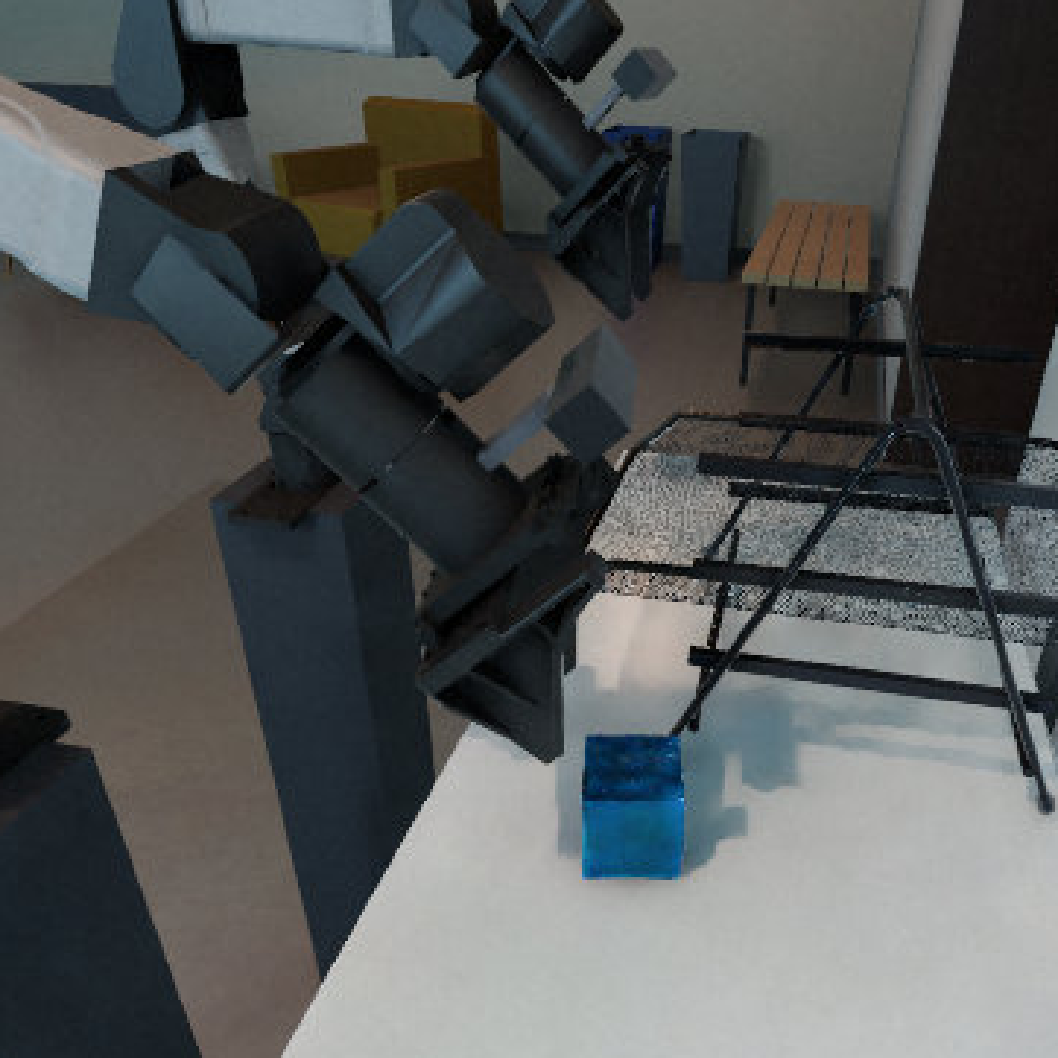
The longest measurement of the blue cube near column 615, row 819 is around 8.0 centimetres.
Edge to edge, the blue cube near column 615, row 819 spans 5.5 centimetres.
